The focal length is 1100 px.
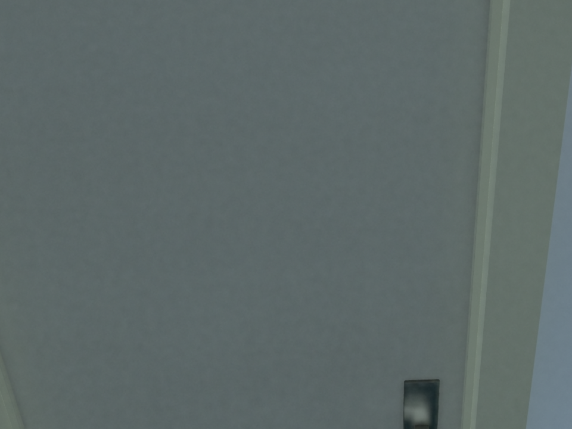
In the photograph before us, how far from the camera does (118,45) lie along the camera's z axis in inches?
63.99

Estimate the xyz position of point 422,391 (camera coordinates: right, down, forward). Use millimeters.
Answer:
(259, 338, 2088)

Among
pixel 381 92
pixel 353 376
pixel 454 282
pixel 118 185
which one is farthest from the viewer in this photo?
pixel 353 376

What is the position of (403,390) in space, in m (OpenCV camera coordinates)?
(0.225, 0.337, 2.099)

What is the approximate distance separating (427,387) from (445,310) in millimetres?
195

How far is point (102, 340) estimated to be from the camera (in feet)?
6.617

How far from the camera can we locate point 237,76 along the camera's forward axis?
5.436 ft

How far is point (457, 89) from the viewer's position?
166.8 centimetres

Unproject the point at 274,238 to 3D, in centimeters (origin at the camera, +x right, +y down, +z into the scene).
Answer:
(-2.0, 4.0, 185.9)

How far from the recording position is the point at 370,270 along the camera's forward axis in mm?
1904

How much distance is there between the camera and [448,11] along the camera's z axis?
1.583m

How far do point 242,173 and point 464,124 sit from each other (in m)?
0.362

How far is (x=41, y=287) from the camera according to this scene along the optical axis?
193.4cm

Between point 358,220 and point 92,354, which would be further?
point 92,354

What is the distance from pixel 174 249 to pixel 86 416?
1.556ft

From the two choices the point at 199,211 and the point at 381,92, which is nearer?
the point at 381,92

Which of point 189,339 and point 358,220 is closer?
point 358,220

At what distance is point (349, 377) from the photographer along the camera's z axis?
6.814 feet

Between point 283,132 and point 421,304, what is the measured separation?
1.460 feet

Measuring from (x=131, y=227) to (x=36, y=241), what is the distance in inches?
6.55

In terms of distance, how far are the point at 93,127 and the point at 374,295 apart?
57.9cm

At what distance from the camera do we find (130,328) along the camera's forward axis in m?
1.997

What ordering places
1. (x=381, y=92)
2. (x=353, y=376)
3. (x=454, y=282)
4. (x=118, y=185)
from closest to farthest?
(x=381, y=92)
(x=118, y=185)
(x=454, y=282)
(x=353, y=376)
